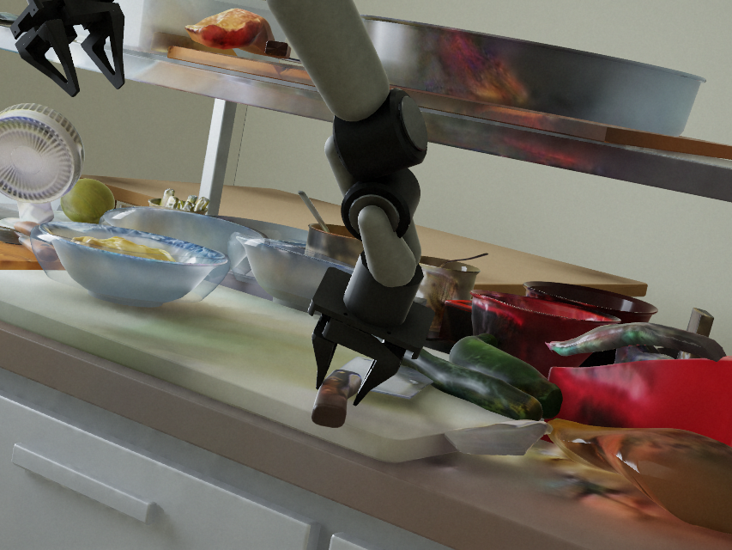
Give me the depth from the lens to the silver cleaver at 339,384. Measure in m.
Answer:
1.39
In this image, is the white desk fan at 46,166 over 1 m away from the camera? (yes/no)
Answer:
Yes.
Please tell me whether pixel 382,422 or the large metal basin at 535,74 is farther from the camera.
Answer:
large metal basin at 535,74
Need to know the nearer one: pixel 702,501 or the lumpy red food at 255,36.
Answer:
pixel 702,501
